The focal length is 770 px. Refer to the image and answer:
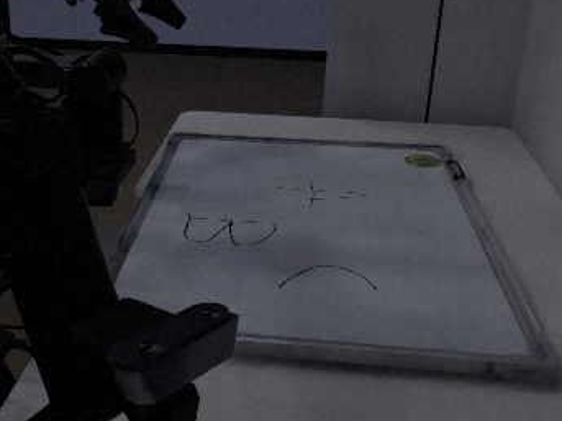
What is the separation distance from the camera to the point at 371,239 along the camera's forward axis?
94.2 centimetres

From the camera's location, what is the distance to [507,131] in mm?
1396

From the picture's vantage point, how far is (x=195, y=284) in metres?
0.82

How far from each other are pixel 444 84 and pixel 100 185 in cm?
65.7

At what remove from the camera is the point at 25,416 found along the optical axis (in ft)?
2.06

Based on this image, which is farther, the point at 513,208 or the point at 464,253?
the point at 513,208

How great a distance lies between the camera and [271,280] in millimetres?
836

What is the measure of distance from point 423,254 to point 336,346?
0.764 feet

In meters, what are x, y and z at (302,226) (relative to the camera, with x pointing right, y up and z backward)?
(0.025, -0.020, -0.964)

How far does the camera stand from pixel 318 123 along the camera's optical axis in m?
1.40

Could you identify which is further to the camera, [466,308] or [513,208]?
[513,208]

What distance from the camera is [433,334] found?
0.76 metres

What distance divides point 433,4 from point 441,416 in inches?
34.20

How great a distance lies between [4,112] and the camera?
0.40 meters

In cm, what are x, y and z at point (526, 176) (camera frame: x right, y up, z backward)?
(36.2, 5.2, -120.3)

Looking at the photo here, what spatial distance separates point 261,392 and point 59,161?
0.34 metres
